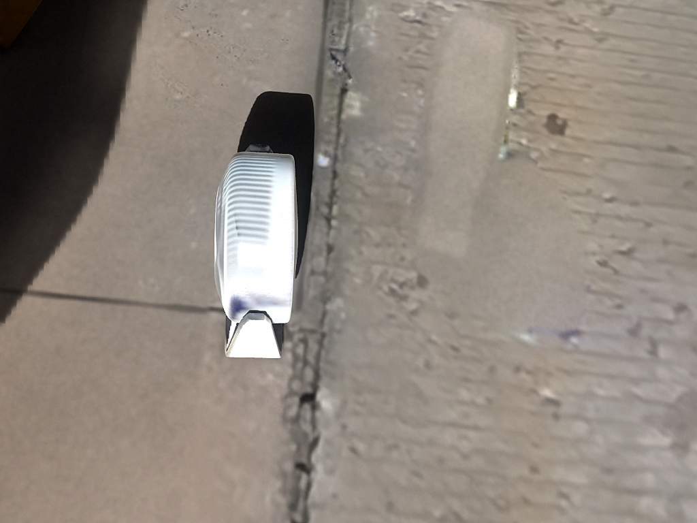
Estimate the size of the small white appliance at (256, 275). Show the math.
Real span ≈ 21.8 cm
Edges: (256, 144), (256, 357)
Span in pixels = 357 - 144 = 213 px
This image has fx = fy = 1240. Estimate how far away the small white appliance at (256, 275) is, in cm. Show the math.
Distance from the camera = focal length × real span / span in pixels = 1240 × 21.8 / 213 = 126.9 cm
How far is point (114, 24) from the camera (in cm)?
146.4
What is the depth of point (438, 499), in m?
1.29
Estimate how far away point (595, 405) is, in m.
1.35
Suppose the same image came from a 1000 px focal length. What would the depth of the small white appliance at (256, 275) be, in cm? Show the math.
Distance from the camera = focal length × real span / span in pixels = 1000 × 21.8 / 213 = 102.3 cm
